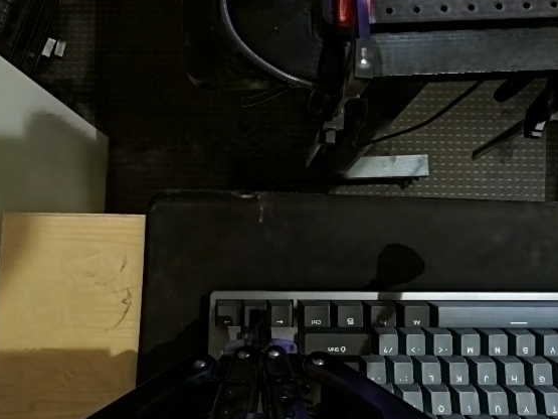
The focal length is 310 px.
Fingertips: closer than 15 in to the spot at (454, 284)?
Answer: Yes
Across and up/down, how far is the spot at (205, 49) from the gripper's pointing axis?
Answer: Left 5.5 cm / up 19.2 cm
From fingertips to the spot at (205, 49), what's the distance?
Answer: Roughly 26.8 cm
